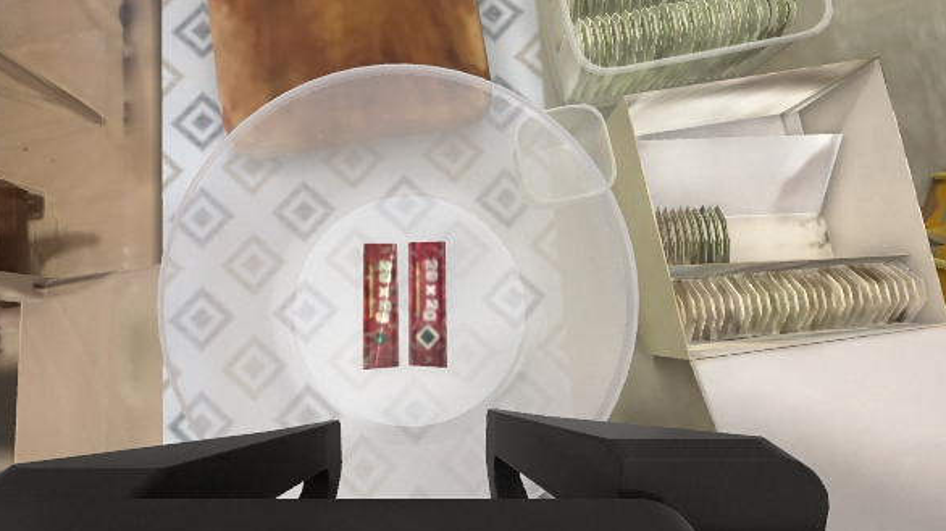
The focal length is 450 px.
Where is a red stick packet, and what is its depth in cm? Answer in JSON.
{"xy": [423, 304], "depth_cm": 31.1}
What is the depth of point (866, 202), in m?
0.29
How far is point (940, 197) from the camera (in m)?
0.31
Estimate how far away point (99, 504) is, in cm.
4.0
